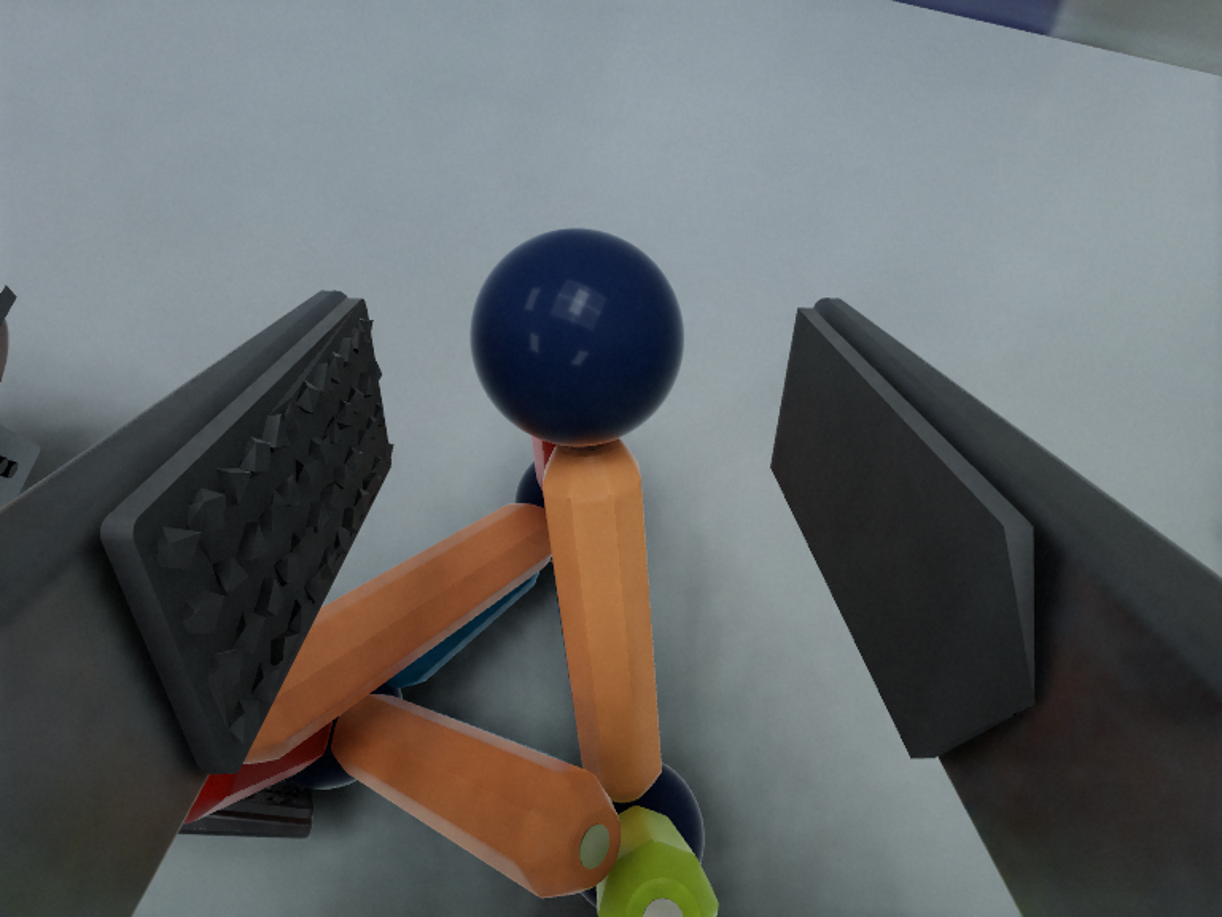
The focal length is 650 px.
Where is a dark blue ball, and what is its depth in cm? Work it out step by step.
Pixel: (557, 309)
Edge pixels: (576, 228), (576, 445)
Apparent size = 445 - 228 = 217 px
True size ~ 3.2 cm
Distance = focal length * true size / apparent size = 650 * 3.2 / 217 = 9.6 cm
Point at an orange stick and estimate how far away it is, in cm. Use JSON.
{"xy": [610, 515], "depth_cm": 10.9}
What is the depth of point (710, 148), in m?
0.239
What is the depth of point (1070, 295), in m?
0.210
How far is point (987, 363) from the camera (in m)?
0.204
